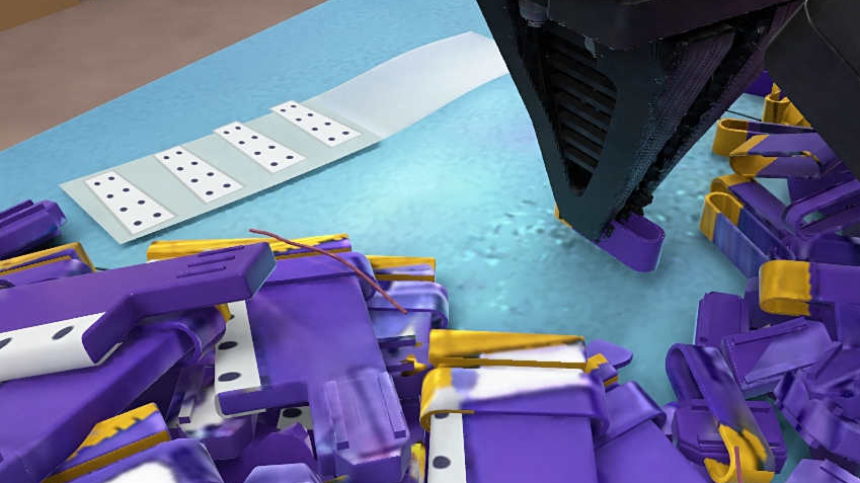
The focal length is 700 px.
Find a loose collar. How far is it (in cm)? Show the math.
Position in the image: (736, 234)
Endpoints: (724, 254), (758, 220)
Apparent size = √((758 − 724)² + (254 − 220)²) = 48 px
Physical size ≈ 1.4 cm
Distance = focal length × physical size ÷ apparent size = 700 × 1.4 ÷ 48 = 20.4 cm
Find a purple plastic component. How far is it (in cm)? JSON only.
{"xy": [110, 306], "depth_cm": 12.9}
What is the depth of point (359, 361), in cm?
14.6
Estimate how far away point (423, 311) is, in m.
0.188
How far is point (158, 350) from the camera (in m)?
0.132
